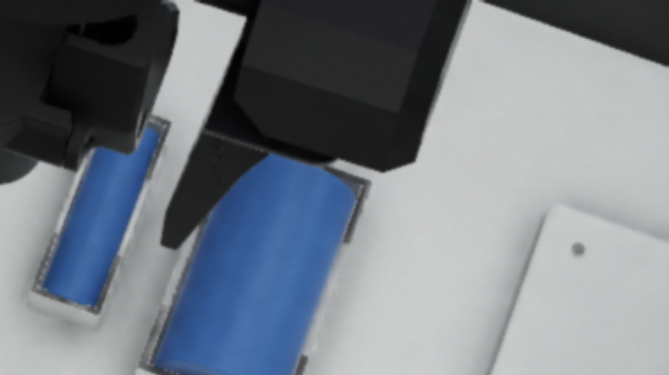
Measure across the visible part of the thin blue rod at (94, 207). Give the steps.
Real span ≈ 1.5 cm
Edge pixels: (74, 200), (128, 221)
Span in pixels = √((128 − 74)² + (221 − 200)²) = 58 px
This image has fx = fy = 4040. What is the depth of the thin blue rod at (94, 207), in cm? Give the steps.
Depth = focal length × real span / span in pixels = 4040 × 1.5 / 58 = 104.5 cm
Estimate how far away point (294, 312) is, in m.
0.981
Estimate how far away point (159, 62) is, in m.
0.777
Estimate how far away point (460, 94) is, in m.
1.028
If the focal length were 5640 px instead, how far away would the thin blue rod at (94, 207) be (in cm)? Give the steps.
Depth = focal length × real span / span in pixels = 5640 × 1.5 / 58 = 145.9 cm
